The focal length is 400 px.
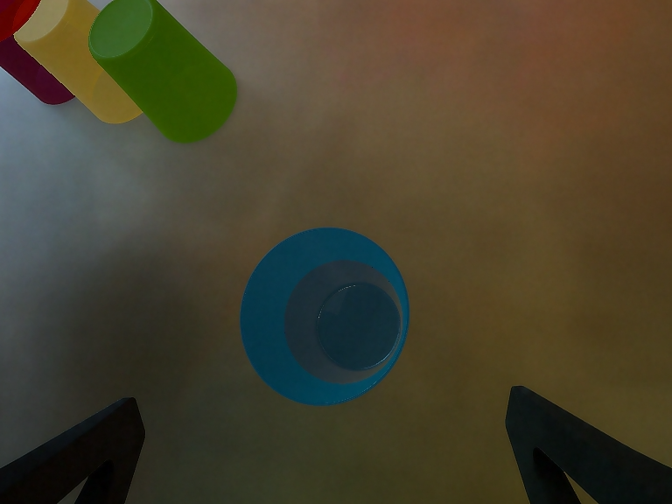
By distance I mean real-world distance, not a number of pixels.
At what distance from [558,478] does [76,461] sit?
105 millimetres

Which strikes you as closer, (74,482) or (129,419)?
(74,482)

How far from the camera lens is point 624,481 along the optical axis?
0.065 meters

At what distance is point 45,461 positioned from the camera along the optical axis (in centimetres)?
7.4

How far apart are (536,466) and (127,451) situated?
0.100m

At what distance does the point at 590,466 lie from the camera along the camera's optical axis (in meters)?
0.073

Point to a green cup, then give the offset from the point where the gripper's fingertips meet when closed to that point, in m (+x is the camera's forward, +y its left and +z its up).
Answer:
(193,80), offset (0.180, 0.099, 0.166)

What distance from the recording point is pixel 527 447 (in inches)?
3.80

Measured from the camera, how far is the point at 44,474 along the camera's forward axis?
73 millimetres

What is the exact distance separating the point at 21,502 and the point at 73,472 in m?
0.013

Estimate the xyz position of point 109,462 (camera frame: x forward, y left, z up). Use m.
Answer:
(0.094, 0.053, -0.050)

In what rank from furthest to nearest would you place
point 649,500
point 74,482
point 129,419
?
point 129,419 → point 74,482 → point 649,500

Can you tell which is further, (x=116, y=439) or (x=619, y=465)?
(x=116, y=439)

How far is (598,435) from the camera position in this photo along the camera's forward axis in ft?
0.251

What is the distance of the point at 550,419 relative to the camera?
8.5 cm

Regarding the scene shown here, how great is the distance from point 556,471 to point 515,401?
0.66 inches

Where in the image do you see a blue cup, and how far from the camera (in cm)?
(325, 281), 22.1 cm

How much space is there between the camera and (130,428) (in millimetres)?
102

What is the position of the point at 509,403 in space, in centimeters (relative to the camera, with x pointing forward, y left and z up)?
(10.5, -4.6, -4.0)
